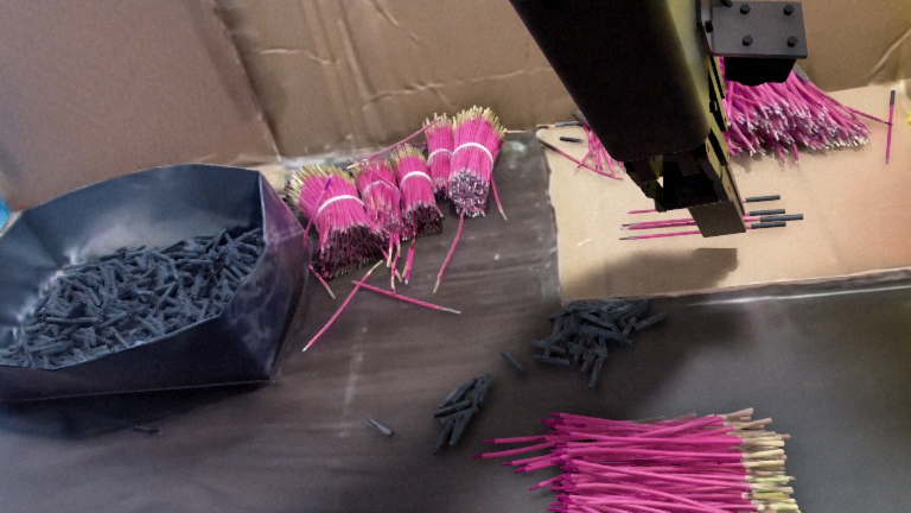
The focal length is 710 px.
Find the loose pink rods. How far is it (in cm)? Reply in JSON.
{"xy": [408, 266], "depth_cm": 47.9}
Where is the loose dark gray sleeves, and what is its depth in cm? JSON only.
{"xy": [622, 308], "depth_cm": 39.9}
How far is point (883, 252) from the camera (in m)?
0.387
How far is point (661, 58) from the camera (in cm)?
22.7
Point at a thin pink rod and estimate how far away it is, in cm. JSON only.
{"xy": [631, 451], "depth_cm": 30.0}
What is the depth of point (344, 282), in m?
0.489
